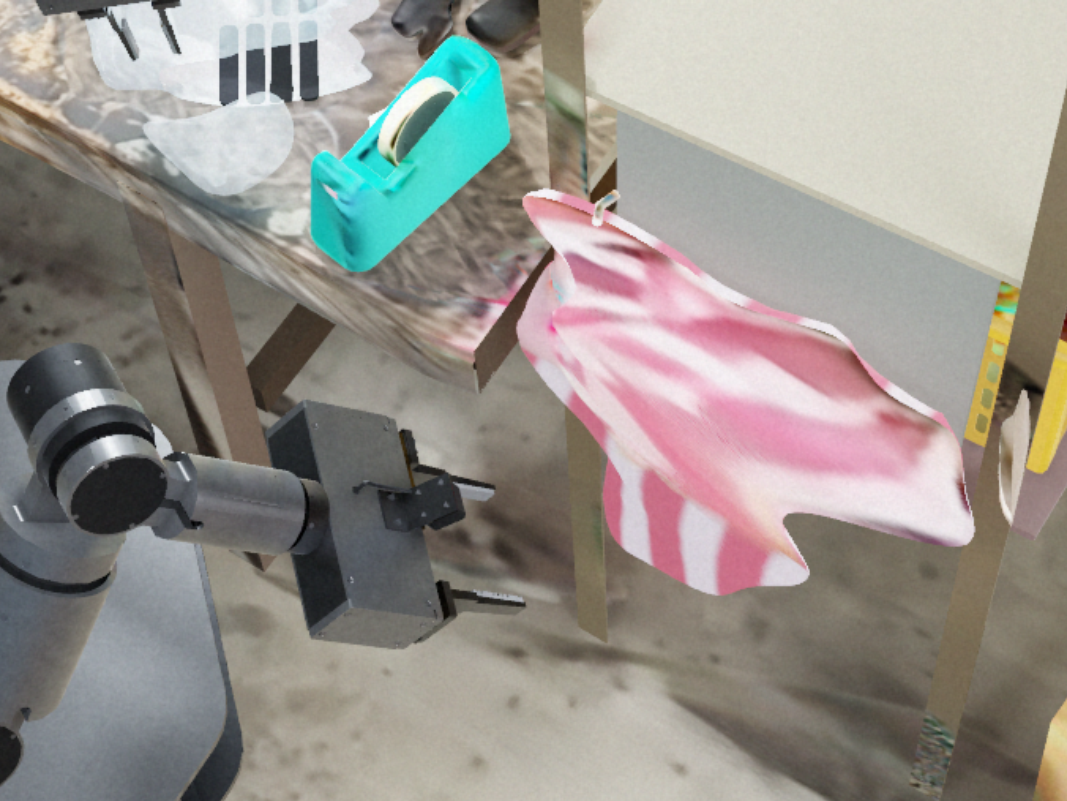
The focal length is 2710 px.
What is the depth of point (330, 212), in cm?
230.7
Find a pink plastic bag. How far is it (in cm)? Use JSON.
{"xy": [785, 421], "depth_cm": 225.0}
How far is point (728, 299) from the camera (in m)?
2.23
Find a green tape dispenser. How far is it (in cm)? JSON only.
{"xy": [469, 97], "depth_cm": 232.4}
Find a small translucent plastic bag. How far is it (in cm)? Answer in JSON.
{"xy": [256, 142], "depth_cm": 239.8}
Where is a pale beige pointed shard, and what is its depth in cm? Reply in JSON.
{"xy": [1010, 460], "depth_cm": 211.0}
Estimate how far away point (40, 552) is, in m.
1.58
